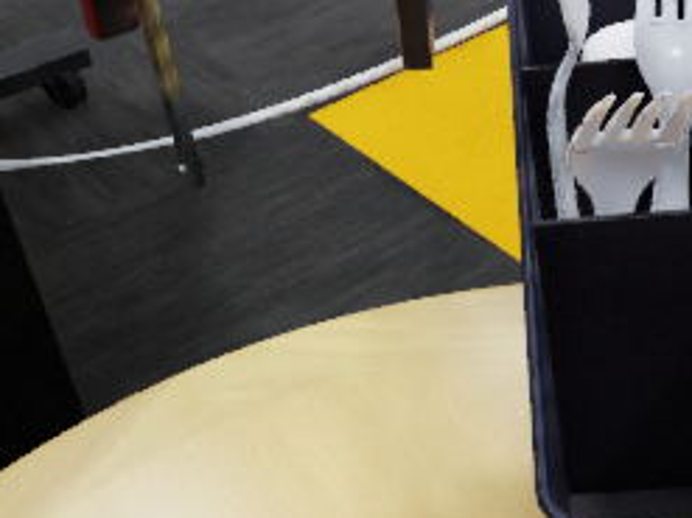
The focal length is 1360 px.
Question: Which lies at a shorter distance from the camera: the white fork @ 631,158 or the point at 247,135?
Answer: white fork @ 631,158

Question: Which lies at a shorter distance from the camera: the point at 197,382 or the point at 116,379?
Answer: point at 197,382

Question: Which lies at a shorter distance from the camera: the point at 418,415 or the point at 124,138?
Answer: point at 418,415

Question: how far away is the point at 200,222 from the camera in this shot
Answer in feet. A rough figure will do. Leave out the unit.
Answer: 5

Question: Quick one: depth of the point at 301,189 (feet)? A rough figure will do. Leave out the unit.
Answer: 5

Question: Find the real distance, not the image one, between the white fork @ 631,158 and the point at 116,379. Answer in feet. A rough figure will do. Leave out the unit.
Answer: 3

